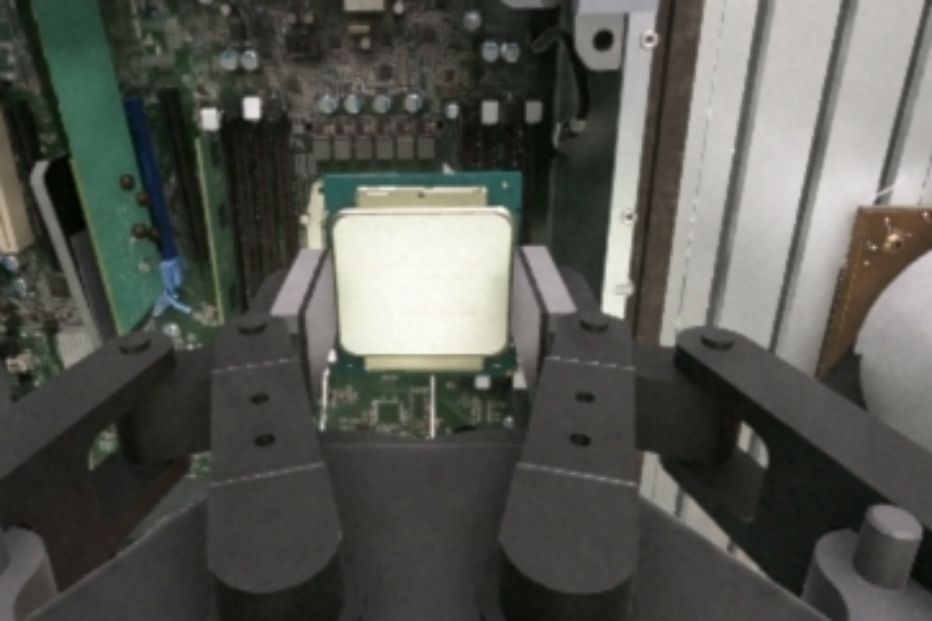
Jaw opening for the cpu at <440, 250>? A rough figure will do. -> 4 centimeters
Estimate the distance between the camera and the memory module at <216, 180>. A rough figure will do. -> 33 centimeters
